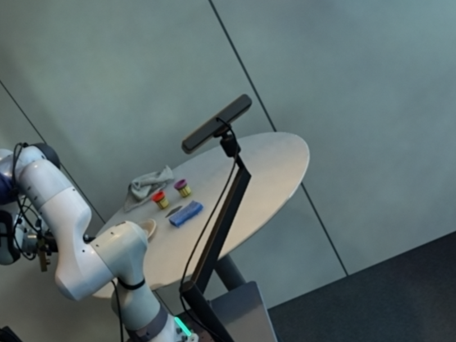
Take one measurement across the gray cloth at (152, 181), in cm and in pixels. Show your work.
Real span: about 23.0 cm
Edges: (125, 200), (170, 170)
Span in the image = sqrt((170 - 125)^2 + (200 - 170)^2) = 54 px
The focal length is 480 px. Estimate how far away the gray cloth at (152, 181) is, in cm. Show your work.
Depth = focal length * real span / span in the image = 480 * 23.0 / 54 = 204.4 cm
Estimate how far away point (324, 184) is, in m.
2.360
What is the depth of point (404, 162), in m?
2.284
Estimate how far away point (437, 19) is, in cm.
197.7
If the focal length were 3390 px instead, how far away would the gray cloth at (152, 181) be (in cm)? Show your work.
Depth = focal length * real span / span in the image = 3390 * 23.0 / 54 = 1443.9 cm
